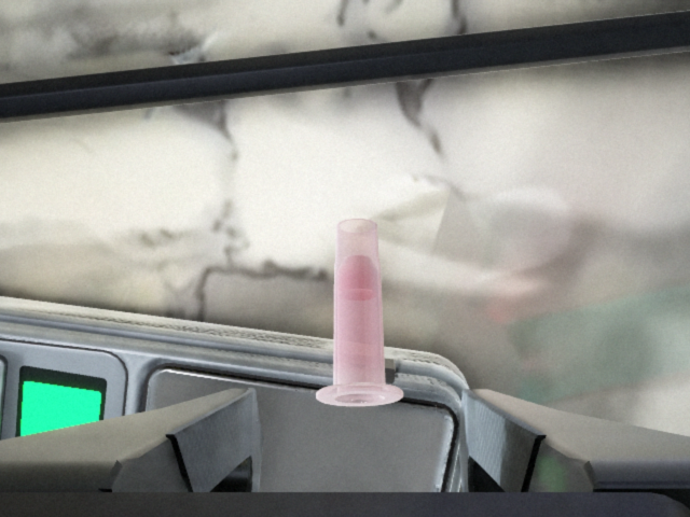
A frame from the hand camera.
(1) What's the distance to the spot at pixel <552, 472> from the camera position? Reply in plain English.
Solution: The camera sees the spot at pixel <552, 472> at a depth of 9 cm.
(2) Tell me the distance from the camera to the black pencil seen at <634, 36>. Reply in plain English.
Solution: The z-distance from the camera to the black pencil seen at <634, 36> is 16 cm.
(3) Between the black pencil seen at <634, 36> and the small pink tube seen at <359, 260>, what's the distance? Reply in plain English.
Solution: The 3D distance between the black pencil seen at <634, 36> and the small pink tube seen at <359, 260> comes to 6 cm.
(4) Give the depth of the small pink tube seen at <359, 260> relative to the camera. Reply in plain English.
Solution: The small pink tube seen at <359, 260> is at a depth of 16 cm.
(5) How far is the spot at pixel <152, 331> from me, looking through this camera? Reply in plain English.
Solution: Looking through the camera, the spot at pixel <152, 331> is about 17 cm away.
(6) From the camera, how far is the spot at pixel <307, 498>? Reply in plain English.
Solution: Looking through the camera, the spot at pixel <307, 498> is about 8 cm away.
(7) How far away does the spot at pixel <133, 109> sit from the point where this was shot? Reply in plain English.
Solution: The estimated depth of the spot at pixel <133, 109> from the camera is 16 cm.
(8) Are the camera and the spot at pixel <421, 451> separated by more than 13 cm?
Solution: yes
